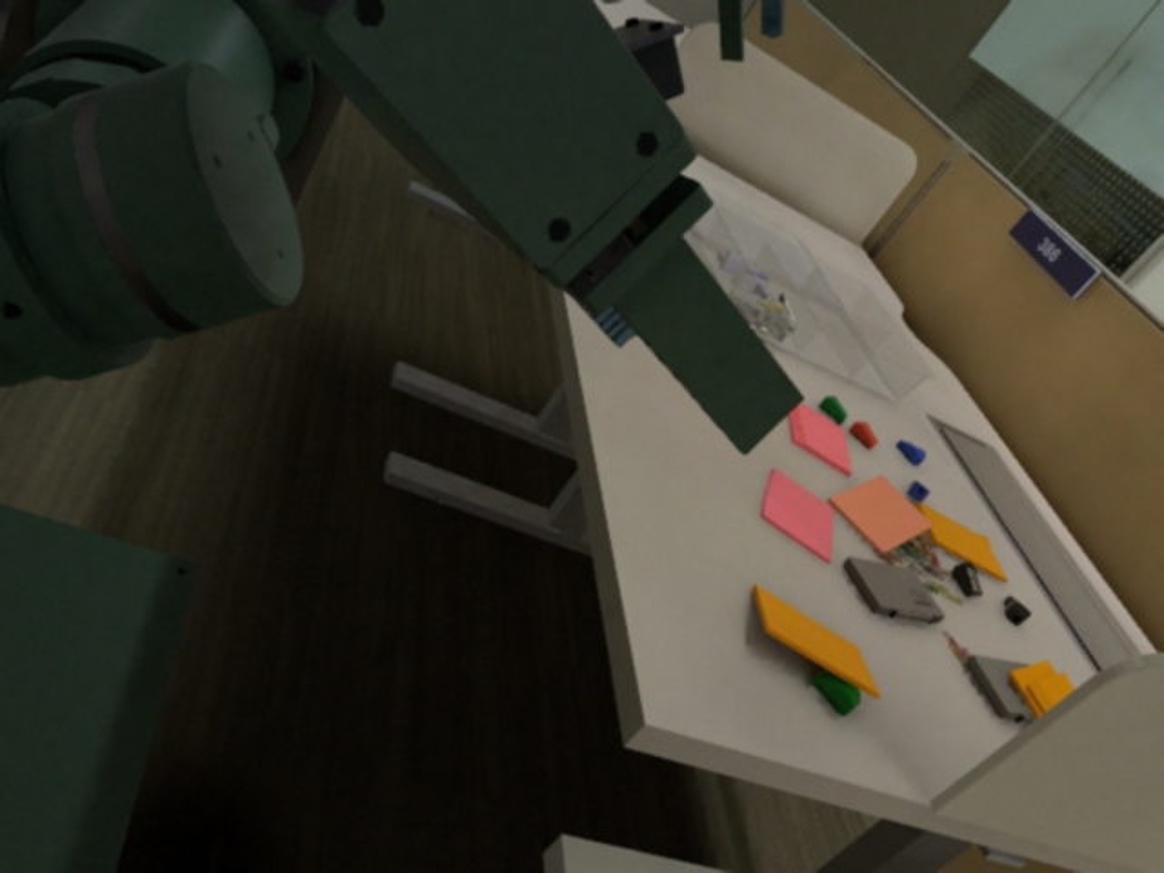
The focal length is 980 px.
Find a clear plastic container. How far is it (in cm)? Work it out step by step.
Pixel: (839, 321)
Endpoints: (705, 253), (934, 375)
Apparent span = √((934 − 705)² + (375 − 253)²) = 259 px
Actual span ≈ 35.3 cm
Distance = focal length × actual span / apparent span = 980 × 35.3 / 259 = 133.6 cm
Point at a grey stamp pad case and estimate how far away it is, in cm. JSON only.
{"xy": [884, 588], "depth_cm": 88.9}
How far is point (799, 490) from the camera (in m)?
0.967
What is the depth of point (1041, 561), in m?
1.193
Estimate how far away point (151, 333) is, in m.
0.329
